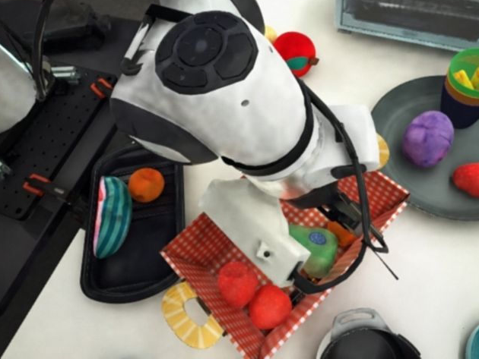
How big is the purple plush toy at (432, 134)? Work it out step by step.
Real size ≈ 8.4 cm
Opposite edges: (407, 160), (449, 118)
Size in pixels = √((449 − 407)² + (160 − 118)²) = 59 px
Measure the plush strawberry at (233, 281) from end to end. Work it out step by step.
Real size ≈ 5.1 cm
Opposite edges: (218, 274), (254, 292)
Size in pixels = √((254 − 218)² + (292 − 274)²) = 40 px
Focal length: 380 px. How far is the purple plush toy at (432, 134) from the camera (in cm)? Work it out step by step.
Distance = focal length × real size ÷ size in pixels = 380 × 8.4 ÷ 59 = 54.1 cm
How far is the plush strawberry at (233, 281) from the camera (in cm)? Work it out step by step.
Distance = focal length × real size ÷ size in pixels = 380 × 5.1 ÷ 40 = 48.4 cm
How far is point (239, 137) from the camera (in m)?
0.267
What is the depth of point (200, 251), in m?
0.513
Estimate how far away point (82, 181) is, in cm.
64.9
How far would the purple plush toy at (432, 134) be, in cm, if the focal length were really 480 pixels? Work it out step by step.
Distance = focal length × real size ÷ size in pixels = 480 × 8.4 ÷ 59 = 68.3 cm
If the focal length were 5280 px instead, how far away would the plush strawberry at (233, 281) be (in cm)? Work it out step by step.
Distance = focal length × real size ÷ size in pixels = 5280 × 5.1 ÷ 40 = 673.2 cm
